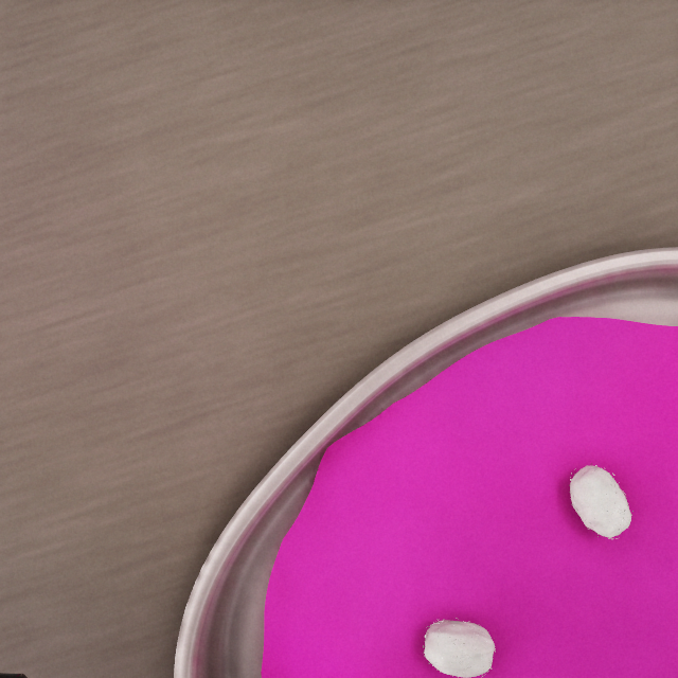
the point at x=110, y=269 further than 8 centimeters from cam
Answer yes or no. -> yes
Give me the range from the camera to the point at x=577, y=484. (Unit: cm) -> 18.3 centimeters
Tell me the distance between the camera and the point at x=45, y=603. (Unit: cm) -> 19.5 centimeters
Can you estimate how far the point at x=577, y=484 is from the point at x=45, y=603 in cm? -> 14.9 centimeters
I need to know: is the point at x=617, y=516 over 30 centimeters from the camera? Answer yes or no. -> no
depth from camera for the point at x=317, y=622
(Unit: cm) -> 18.9 centimeters
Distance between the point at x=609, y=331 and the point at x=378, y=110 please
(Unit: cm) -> 9.0 centimeters
